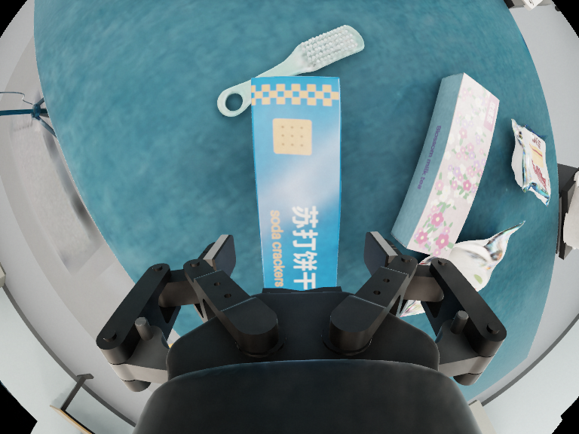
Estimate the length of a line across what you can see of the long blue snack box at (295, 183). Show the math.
Real size ≈ 4.9 cm
Endpoints: (255, 183), (341, 183)
Size in pixels = 341 - 255 = 86 px
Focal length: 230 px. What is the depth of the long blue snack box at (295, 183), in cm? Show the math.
Distance = focal length * real size / size in pixels = 230 * 4.9 / 86 = 13.1 cm
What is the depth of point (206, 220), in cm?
24.7
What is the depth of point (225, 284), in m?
0.08
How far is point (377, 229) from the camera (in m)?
0.25
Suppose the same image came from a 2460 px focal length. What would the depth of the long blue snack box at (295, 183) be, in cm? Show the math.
Distance = focal length * real size / size in pixels = 2460 * 4.9 / 86 = 140.2 cm
